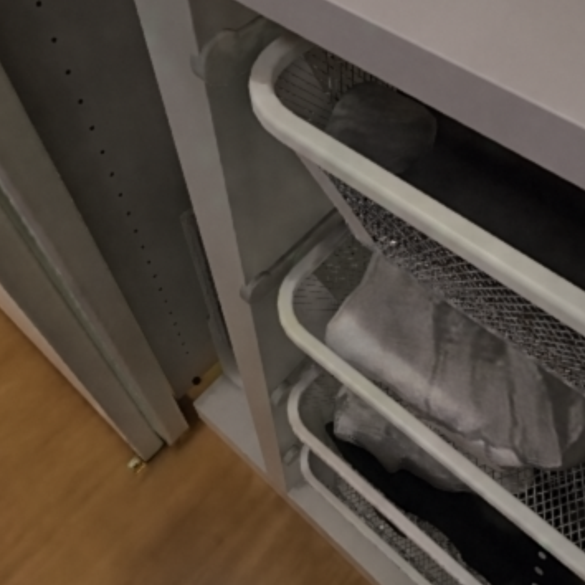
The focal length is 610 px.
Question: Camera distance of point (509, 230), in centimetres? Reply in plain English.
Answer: The camera is 25.9 centimetres from point (509, 230).

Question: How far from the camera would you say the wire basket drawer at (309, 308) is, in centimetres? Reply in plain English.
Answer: 44.7 centimetres.

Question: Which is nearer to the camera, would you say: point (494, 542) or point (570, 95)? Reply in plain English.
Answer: The nearer one is point (570, 95).

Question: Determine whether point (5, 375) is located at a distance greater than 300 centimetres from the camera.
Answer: No.

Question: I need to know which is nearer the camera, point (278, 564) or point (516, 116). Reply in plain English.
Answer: point (516, 116)

